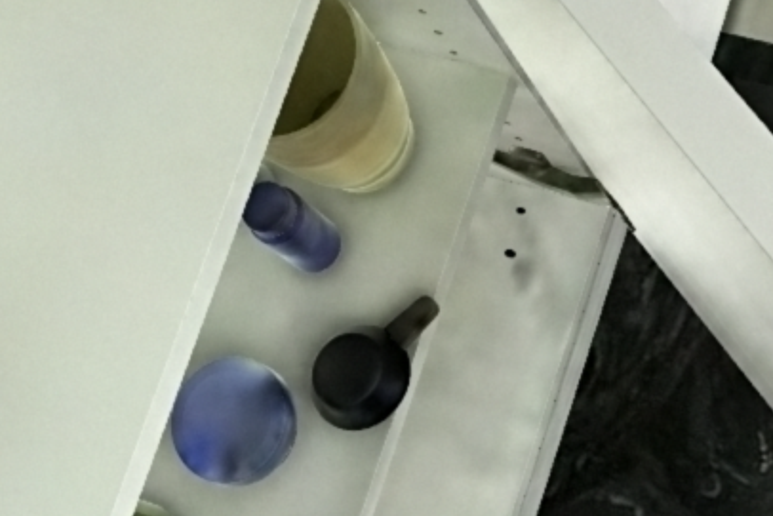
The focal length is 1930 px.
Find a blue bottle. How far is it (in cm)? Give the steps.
Position in the image: (318, 238)
Edge pixels: (283, 256), (319, 212)
Apparent span = sqrt((319 - 283)^2 + (256 - 212)^2) = 57 px
True span: about 3.2 cm
Depth = focal length * true span / apparent span = 1930 * 3.2 / 57 = 108.4 cm
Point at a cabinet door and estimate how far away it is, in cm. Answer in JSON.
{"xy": [749, 227], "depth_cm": 45.0}
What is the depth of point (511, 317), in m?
1.346
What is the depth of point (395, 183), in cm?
110.2
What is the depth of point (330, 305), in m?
1.091
